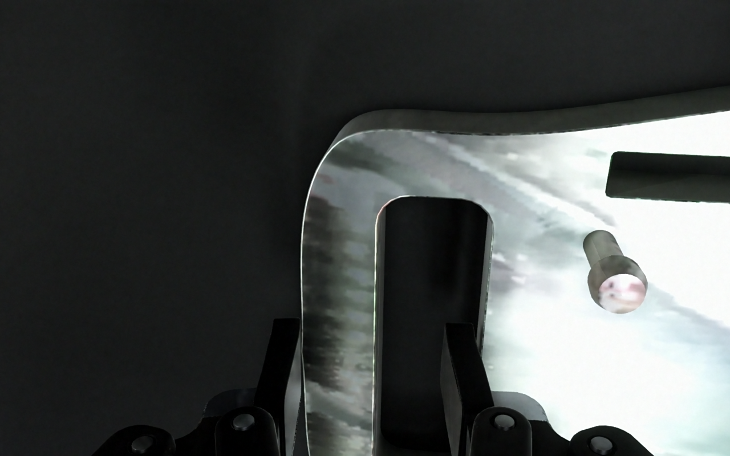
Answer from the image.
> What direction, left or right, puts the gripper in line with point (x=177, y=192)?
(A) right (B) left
(B) left
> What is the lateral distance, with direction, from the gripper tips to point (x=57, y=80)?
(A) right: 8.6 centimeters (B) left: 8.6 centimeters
(B) left: 8.6 centimeters
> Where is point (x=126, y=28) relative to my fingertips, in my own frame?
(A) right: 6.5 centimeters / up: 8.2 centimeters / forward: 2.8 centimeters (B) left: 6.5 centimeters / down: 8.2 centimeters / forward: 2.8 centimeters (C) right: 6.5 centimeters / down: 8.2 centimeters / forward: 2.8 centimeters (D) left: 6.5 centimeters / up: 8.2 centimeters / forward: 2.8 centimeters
(D) left: 6.5 centimeters / up: 8.2 centimeters / forward: 2.8 centimeters
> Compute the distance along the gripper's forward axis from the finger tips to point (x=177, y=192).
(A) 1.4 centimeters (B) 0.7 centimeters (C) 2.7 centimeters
(C) 2.7 centimeters
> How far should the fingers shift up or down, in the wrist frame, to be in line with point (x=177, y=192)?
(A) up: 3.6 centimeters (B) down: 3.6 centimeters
(A) up: 3.6 centimeters
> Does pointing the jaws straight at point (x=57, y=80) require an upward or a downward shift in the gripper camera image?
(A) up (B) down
(A) up
